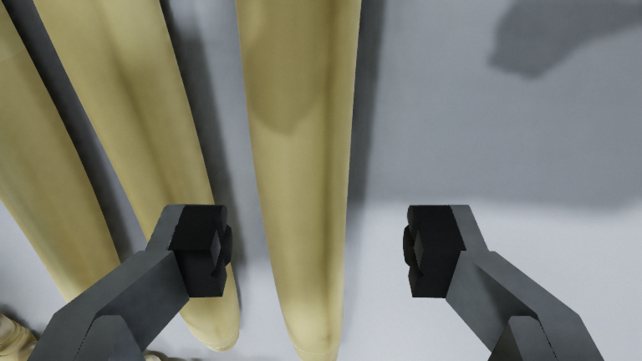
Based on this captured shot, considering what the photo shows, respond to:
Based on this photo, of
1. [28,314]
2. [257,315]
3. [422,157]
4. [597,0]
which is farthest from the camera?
[28,314]

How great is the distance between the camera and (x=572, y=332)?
73 mm

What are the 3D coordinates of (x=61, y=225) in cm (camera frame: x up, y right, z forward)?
(-1.9, -11.0, 17.4)

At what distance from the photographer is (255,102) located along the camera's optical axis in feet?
0.377

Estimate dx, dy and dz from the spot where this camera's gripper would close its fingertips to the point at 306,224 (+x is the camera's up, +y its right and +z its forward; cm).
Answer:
(-0.5, -0.4, 3.0)

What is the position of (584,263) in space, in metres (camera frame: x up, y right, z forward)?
(-0.033, 0.104, 0.161)

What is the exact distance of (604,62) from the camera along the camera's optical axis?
0.371 feet

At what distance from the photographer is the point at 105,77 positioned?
0.382 ft

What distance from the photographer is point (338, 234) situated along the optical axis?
0.151 m

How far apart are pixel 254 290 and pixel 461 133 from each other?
0.141m

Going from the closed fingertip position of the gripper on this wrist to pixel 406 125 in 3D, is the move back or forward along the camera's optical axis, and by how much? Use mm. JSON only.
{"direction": "forward", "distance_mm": 28}

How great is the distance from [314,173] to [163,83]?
5.4 cm

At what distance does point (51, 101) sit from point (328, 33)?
0.395ft

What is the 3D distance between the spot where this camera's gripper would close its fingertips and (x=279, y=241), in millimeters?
44

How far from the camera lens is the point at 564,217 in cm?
14.9

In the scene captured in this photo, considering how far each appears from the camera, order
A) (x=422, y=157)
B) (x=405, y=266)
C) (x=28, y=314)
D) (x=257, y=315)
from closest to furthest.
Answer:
(x=422, y=157), (x=405, y=266), (x=257, y=315), (x=28, y=314)

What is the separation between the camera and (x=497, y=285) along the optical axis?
8.3cm

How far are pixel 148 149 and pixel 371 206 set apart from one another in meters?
0.086

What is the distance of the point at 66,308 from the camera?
0.077m

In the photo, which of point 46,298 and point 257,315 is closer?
point 257,315

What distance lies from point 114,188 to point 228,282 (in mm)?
69

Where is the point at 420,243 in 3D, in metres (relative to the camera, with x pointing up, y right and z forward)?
(-0.014, 0.023, 0.093)

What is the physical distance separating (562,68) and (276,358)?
0.767 ft

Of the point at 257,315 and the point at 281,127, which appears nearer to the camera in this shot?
the point at 281,127

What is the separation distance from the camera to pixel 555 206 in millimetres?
147

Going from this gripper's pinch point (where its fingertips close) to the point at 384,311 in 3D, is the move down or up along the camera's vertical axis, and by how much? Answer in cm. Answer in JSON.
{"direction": "down", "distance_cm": 5.7}

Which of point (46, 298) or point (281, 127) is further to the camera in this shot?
point (46, 298)
